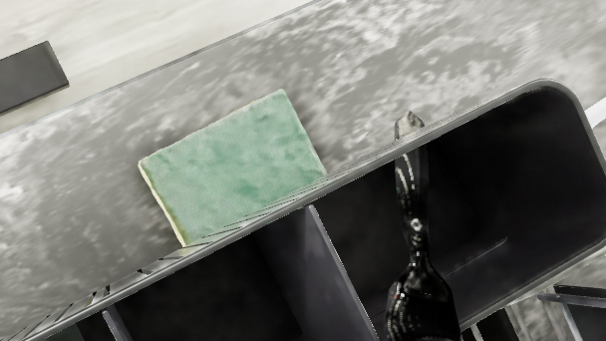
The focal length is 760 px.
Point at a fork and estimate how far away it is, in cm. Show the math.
Position in the image: (413, 299)
Endpoints: (386, 308), (455, 308)
Apparent size = 455 − 386 = 69 px
True size ≈ 2.2 cm
Distance = focal length × true size ÷ apparent size = 760 × 2.2 ÷ 69 = 24.2 cm
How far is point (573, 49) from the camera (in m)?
0.433
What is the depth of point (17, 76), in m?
1.053
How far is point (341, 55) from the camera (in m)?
0.395
